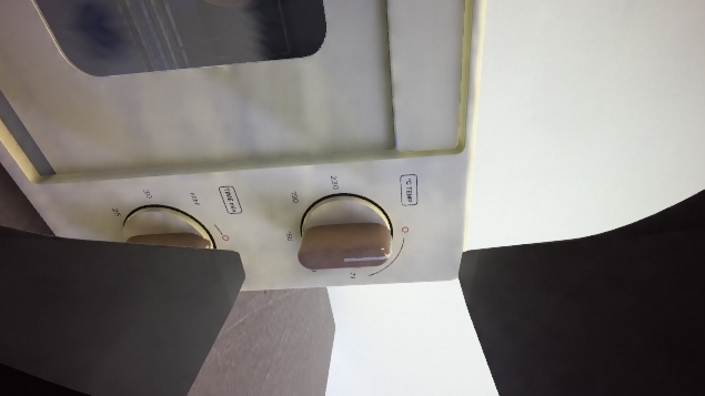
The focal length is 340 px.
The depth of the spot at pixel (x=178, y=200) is 14 cm.
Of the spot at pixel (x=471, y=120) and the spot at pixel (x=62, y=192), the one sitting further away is the spot at pixel (x=62, y=192).
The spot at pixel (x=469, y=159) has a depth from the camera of 12 cm.
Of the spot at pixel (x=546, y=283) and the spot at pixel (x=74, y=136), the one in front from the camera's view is the spot at pixel (x=546, y=283).
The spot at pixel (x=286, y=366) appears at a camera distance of 49 cm.
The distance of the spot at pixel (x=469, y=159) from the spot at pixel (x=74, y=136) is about 14 cm.
